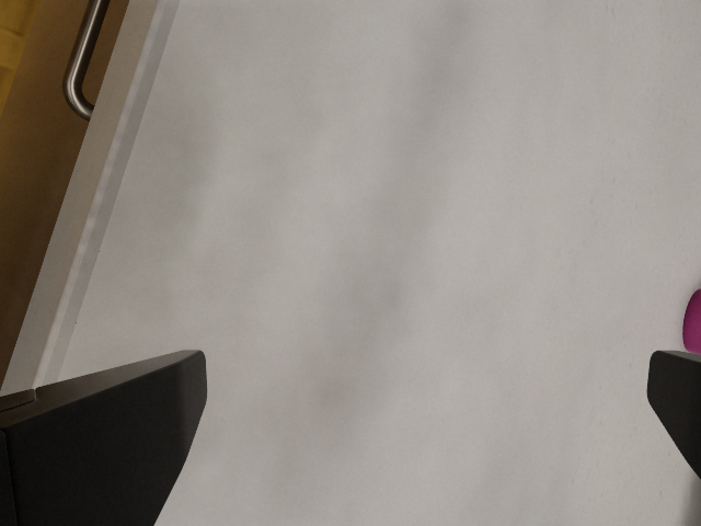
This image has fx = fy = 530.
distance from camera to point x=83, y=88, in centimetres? 36.8
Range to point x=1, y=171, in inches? 23.1
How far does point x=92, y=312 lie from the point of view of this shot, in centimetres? 14.6
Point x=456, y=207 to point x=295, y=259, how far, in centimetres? 8.7
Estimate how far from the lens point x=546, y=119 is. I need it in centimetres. 27.2
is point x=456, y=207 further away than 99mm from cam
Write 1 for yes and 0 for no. 1
